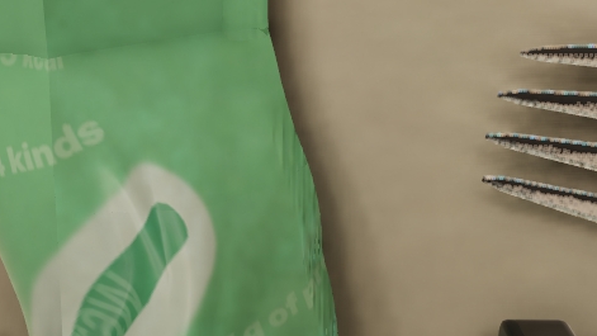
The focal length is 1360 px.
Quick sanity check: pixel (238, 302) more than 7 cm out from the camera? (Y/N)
Y
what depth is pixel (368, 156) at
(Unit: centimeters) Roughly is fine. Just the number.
17
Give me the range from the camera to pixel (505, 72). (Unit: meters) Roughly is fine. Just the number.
0.17
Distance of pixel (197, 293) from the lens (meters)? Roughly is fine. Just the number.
0.14
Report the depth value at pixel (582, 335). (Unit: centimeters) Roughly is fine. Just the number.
17
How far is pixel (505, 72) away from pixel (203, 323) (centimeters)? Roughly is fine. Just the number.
5
